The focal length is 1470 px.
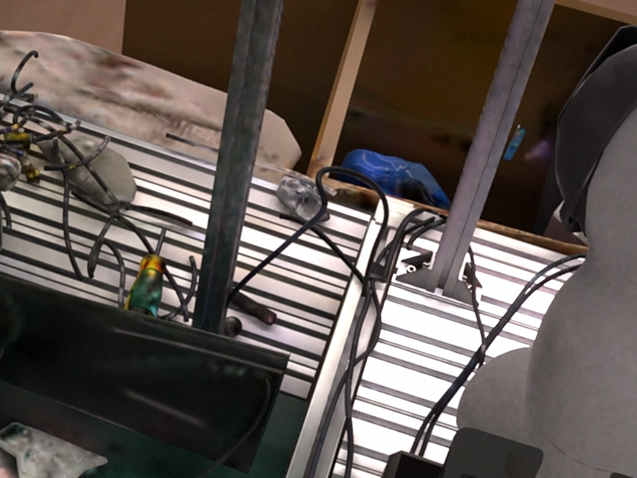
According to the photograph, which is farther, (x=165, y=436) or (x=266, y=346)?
(x=266, y=346)

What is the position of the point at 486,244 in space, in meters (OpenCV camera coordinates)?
(0.192, 0.007, 1.679)

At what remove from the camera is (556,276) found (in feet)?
5.286

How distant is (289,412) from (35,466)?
26.9 centimetres

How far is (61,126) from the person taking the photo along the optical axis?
173.4cm

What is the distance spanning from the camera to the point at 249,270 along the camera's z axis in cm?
165.4

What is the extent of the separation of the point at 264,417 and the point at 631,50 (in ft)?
2.263

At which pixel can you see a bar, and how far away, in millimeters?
(243, 305), 1596 millimeters

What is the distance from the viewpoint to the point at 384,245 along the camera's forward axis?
5.394 feet

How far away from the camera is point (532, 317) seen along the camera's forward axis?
162.2 centimetres

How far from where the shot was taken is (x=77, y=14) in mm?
2878

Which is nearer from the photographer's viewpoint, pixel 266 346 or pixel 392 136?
pixel 266 346

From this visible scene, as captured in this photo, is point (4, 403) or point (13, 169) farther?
point (13, 169)

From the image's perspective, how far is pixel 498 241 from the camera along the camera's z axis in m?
1.672

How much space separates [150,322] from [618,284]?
721mm

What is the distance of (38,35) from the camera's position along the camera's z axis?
192.6cm

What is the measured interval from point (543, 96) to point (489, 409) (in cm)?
117.1

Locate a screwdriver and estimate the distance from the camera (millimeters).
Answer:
(149, 278), 1568 millimeters

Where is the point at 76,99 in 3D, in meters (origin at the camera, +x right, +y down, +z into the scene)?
(-0.305, -0.176, 1.853)
